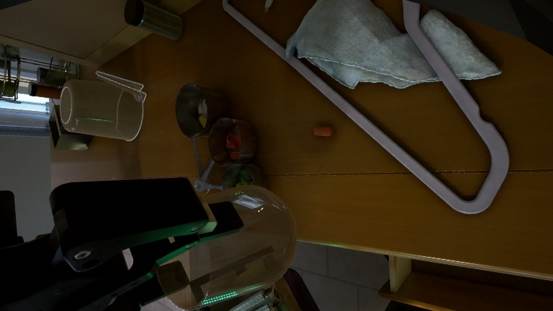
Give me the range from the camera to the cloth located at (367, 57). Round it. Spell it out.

Eleven inches

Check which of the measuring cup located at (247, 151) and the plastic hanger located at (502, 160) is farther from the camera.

The measuring cup

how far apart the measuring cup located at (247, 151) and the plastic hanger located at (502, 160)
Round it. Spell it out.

Eleven inches

